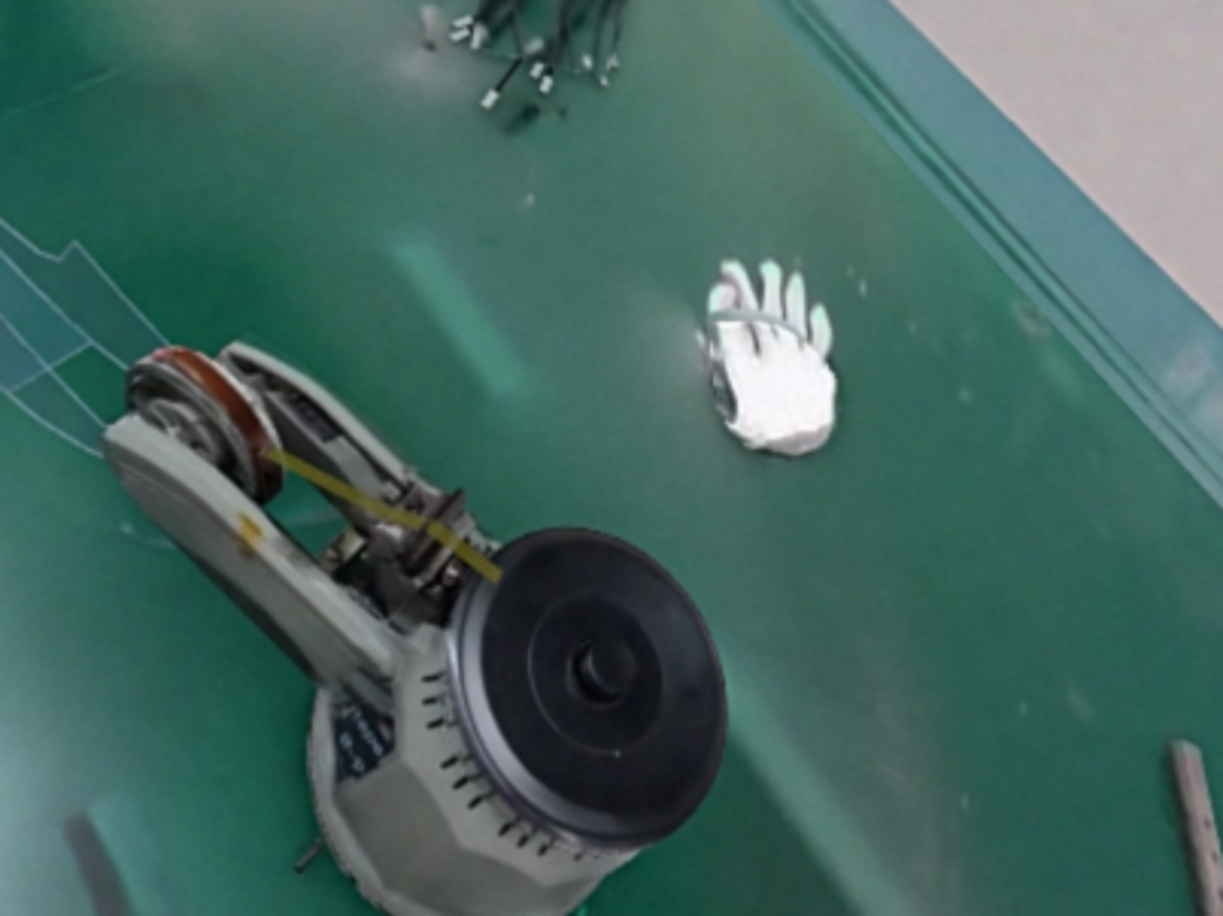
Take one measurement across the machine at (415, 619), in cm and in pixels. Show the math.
Actual size ≈ 26.9 cm
Opposite edges: (230, 346), (595, 885)
Size in pixels = sqrt((595 - 230)^2 + (885 - 346)^2) = 651 px
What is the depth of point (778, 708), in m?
0.542
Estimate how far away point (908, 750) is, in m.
0.567
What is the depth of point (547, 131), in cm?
73.6
